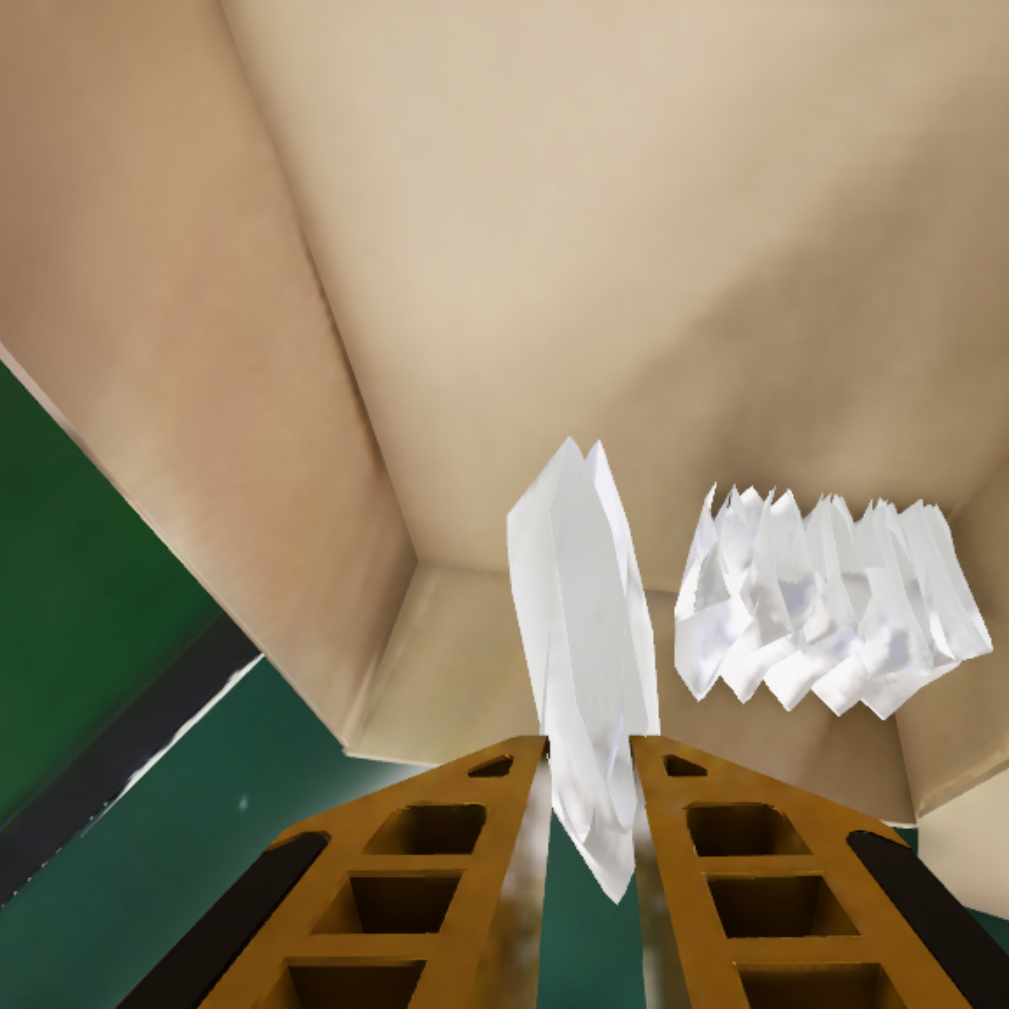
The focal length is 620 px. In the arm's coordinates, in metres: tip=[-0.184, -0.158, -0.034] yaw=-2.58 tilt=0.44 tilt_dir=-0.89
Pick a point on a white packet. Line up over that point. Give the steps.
White packet: pixel (582, 536)
Going straight down, the gripper lands at: (589, 745)
Gap right in the picture ≈ -0.001 m
Gap up in the picture ≈ 0.034 m
Picture right, in the arm's axes = (cos(yaw), sin(yaw)) = (cos(-2.58), sin(-2.58)) = (-0.846, -0.533)
Picture up, in the arm's axes = (-sin(yaw), cos(yaw)) = (0.533, -0.846)
Move = gap right * picture right + gap up * picture up = -0.001 * (-0.846, -0.533) + 0.034 * (0.533, -0.846) = (0.019, -0.028) m
New position = tip + move = (-0.184, -0.158) + (0.019, -0.028) = (-0.165, -0.186) m
Length of the move = sqrt(0.019^2 + (-0.028)^2) = 0.034 m
Lined up already (within 0.02 m)? 0.034 >= 0.02, so no
